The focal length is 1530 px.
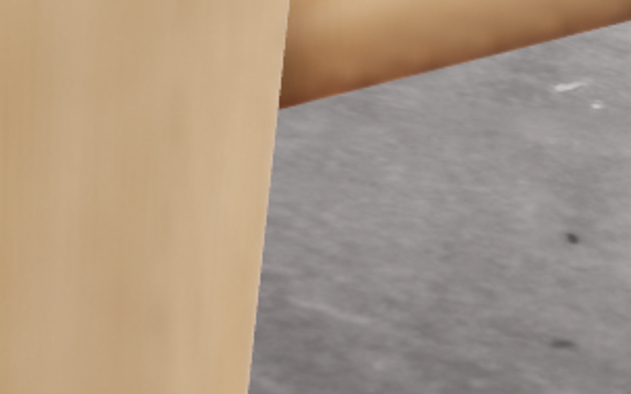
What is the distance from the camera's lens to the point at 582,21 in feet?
0.303

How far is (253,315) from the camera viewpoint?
94 millimetres

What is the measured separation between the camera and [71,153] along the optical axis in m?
0.083

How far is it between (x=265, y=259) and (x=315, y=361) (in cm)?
4.5

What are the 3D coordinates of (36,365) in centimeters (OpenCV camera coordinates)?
(-1.6, 1.0, 8.9)

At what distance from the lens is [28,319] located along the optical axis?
8.7 cm

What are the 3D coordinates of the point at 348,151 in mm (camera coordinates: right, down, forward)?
(9, -13, 428)

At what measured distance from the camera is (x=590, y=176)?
0.429m

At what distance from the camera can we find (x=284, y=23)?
3.37 inches

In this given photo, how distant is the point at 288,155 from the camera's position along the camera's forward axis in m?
0.421

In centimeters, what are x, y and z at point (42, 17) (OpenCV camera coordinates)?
(-1.4, -0.9, 7.9)

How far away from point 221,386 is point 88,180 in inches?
0.67

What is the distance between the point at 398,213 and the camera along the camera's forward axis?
15.60 inches

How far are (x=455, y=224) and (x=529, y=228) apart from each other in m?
0.019

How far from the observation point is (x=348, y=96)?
1.519 ft

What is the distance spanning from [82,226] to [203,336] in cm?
1.0
